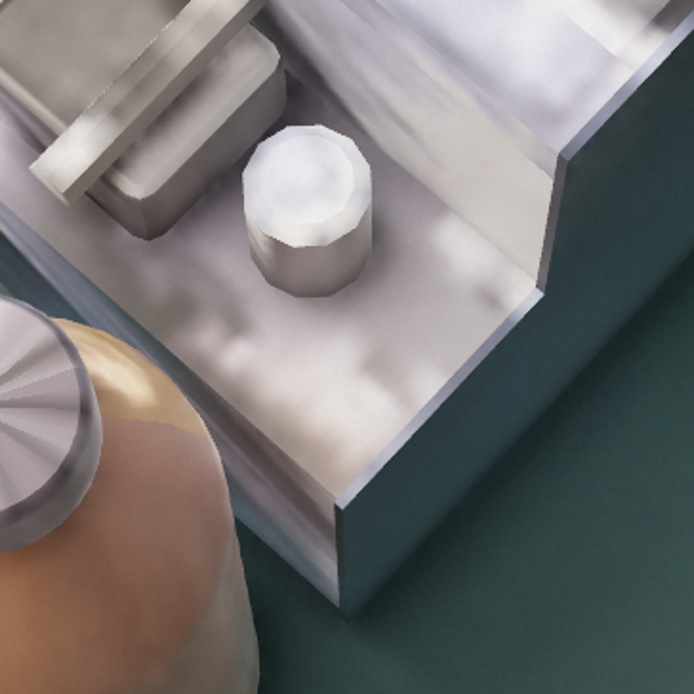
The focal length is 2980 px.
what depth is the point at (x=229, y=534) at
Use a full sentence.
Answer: Seen from the camera, the point at (x=229, y=534) lies at a depth of 470 mm.
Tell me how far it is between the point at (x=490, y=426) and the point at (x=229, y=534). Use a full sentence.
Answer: A straight line from the point at (x=490, y=426) to the point at (x=229, y=534) would be 115 mm long.
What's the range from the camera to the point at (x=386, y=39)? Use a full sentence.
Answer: In this image, the depth of the point at (x=386, y=39) is roughly 476 mm.
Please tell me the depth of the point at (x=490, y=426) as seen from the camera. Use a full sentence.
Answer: The point at (x=490, y=426) is at a depth of 574 mm.
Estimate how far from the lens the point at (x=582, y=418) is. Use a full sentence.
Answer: In camera coordinates, the point at (x=582, y=418) has a depth of 616 mm.
